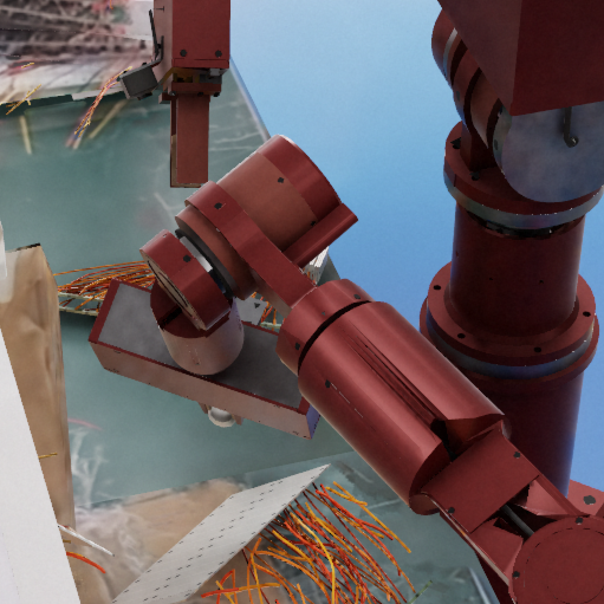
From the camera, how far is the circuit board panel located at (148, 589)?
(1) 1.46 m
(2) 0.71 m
1
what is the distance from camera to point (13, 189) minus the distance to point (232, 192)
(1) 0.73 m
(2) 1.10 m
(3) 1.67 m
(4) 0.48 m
1
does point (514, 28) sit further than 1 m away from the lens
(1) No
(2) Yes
2
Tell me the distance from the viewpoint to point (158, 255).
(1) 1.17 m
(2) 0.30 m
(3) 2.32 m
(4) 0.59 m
1
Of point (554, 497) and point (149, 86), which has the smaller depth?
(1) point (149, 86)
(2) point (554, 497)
2
